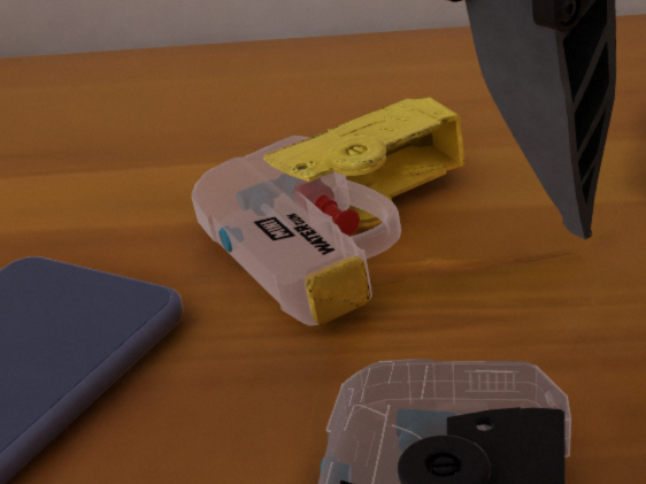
The depth of the yellow water gun at column 271, row 207 is 0.371 meters.
The depth of the surface at column 543, row 308 is 0.345 meters.
The depth of the surface at column 261, row 404 is 0.315 meters.
